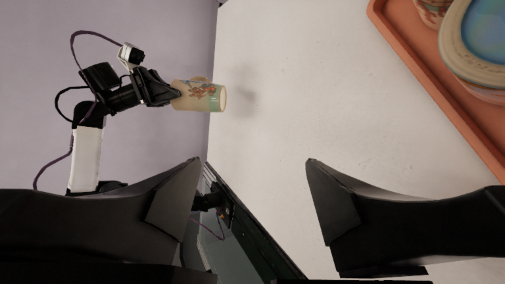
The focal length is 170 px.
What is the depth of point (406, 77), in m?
0.237
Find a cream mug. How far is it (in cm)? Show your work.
Position in the image: (192, 89)
Edges: (181, 94), (226, 94)
Apparent size = 226 - 181 = 45 px
Physical size: about 12.7 cm
Depth = focal length * physical size / apparent size = 170 * 12.7 / 45 = 48.0 cm
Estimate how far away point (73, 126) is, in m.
0.428
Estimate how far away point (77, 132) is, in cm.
43.4
